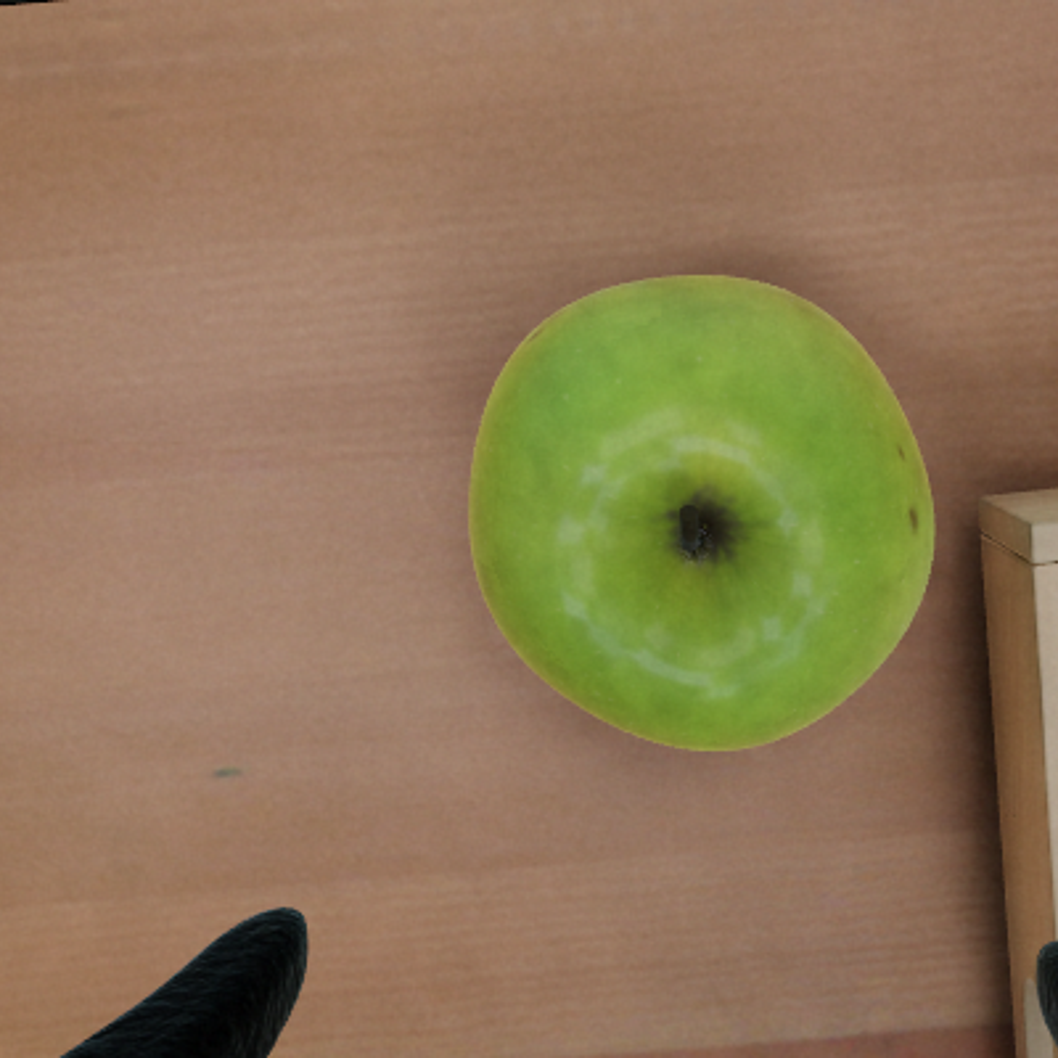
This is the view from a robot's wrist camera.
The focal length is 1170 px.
Question: how wide is the green apple, more than 5cm? Reply YES or NO.
Answer: YES.

